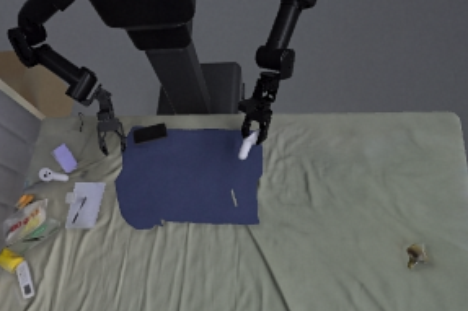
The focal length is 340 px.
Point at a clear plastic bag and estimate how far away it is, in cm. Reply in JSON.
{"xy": [18, 246], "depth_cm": 154.1}
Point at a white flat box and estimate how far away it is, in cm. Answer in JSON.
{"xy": [88, 205], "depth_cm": 153.9}
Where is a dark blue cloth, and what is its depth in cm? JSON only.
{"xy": [183, 160], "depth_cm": 153.7}
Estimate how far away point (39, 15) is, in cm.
117.8
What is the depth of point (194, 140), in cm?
155.8
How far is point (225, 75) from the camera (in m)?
1.92
